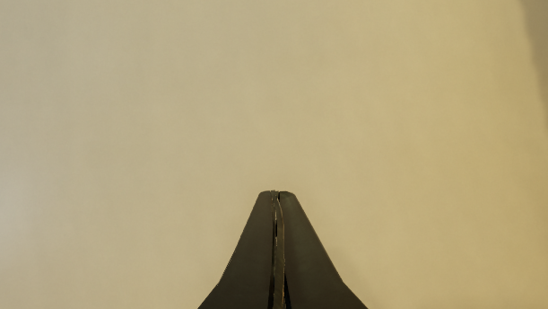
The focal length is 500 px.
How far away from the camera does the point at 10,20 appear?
15.6cm

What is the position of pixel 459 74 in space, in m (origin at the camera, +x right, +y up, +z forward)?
(0.065, 0.028, 0.174)

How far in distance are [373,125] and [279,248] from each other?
96 millimetres

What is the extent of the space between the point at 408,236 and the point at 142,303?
82 mm

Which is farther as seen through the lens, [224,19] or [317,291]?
[224,19]

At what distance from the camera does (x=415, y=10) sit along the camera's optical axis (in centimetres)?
17.8

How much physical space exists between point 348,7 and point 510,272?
0.102 m

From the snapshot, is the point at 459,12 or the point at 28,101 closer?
the point at 28,101

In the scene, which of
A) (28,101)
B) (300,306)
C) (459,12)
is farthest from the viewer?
(459,12)

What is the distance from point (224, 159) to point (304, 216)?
0.068 m

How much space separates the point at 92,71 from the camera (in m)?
0.155

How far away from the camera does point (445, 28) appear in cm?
17.8

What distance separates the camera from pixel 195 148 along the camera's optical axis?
0.154 m

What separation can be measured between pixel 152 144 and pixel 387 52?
86 millimetres

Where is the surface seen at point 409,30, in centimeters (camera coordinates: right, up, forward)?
(4.8, 4.4, 17.5)

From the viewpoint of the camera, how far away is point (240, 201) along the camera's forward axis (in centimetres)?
15.2

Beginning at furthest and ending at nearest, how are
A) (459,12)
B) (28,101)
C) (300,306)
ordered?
1. (459,12)
2. (28,101)
3. (300,306)

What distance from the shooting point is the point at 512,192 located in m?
0.165

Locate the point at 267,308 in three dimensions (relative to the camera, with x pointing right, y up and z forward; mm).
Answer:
(-1, -19, 63)

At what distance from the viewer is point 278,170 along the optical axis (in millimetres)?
156

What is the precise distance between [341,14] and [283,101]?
39mm

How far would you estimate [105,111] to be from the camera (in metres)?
0.153
